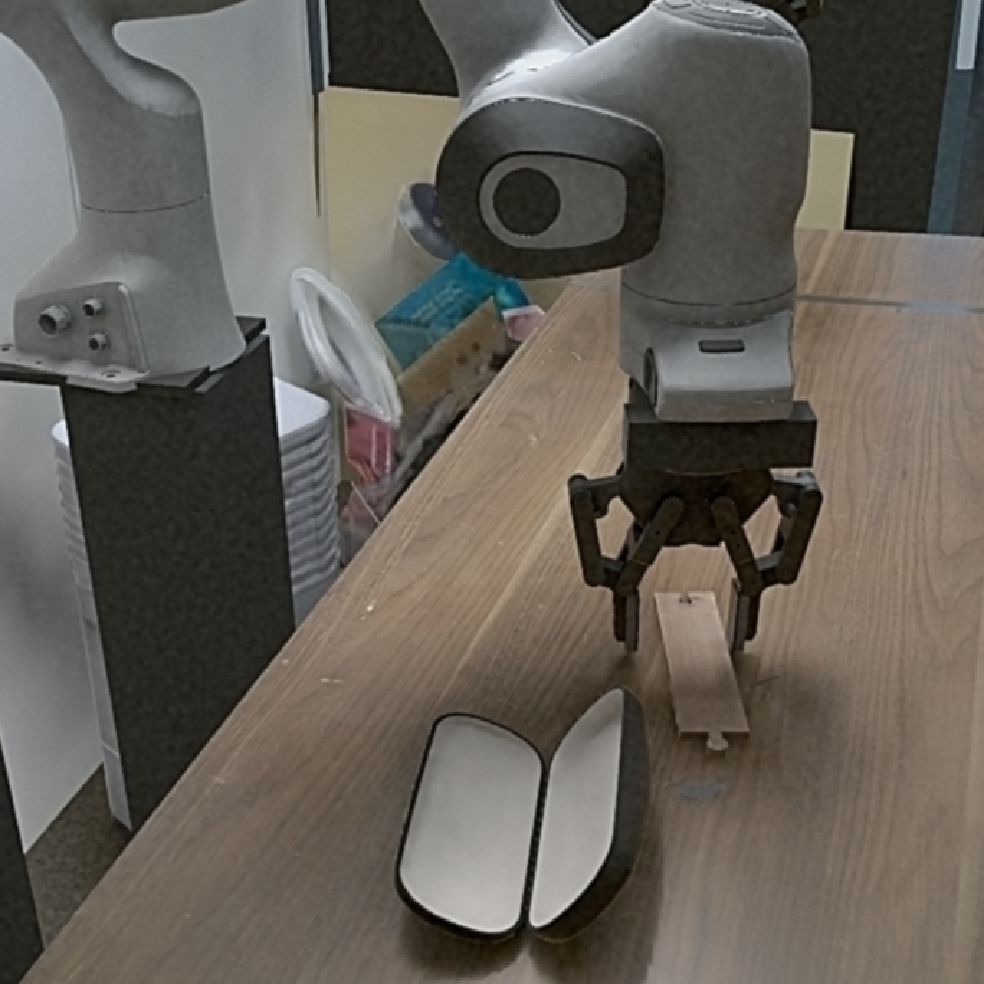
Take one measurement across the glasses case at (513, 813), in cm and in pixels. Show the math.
Actual size ≈ 11.9 cm
Edge pixels: (405, 813), (649, 813)
Size in pixels = 649 - 405 = 244 px
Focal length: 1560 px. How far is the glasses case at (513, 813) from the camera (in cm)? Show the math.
Distance from the camera = focal length * actual size / size in pixels = 1560 * 11.9 / 244 = 76.1 cm
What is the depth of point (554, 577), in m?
0.99
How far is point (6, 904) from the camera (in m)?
1.11
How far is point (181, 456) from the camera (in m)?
1.34
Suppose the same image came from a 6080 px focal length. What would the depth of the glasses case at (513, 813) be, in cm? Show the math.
Distance from the camera = focal length * actual size / size in pixels = 6080 * 11.9 / 244 = 296.5 cm
